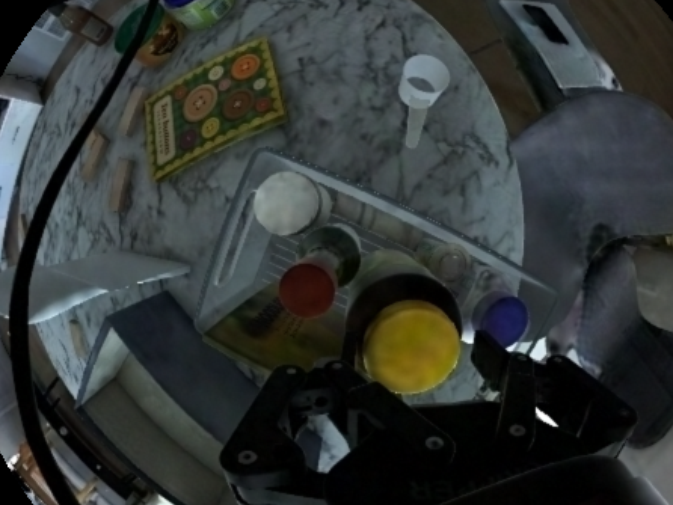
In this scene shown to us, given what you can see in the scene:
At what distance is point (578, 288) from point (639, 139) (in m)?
0.449

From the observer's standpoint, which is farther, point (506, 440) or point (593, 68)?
point (593, 68)

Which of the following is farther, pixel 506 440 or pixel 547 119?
pixel 547 119

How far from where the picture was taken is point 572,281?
54.5 centimetres

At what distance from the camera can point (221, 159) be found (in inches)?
11.70

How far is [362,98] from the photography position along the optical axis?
27.6 centimetres

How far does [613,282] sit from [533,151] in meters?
0.494

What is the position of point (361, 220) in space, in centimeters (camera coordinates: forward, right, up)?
(27.1, 2.4, 3.1)

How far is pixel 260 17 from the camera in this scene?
0.268m

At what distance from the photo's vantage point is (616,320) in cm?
54.3

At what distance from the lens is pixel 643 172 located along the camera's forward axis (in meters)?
0.277

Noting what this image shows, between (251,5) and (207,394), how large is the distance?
1.649ft

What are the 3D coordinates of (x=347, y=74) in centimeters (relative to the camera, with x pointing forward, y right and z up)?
(27.3, 1.0, 20.5)

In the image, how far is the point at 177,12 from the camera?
22.4cm

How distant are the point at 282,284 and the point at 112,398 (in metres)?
0.494

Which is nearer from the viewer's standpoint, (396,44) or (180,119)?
(396,44)

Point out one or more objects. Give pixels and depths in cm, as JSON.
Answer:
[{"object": "yellow bordered book", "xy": [177, 130], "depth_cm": 28.3}, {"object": "white sheet", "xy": [65, 284], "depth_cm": 13.8}]

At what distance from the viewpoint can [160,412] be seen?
1.177ft
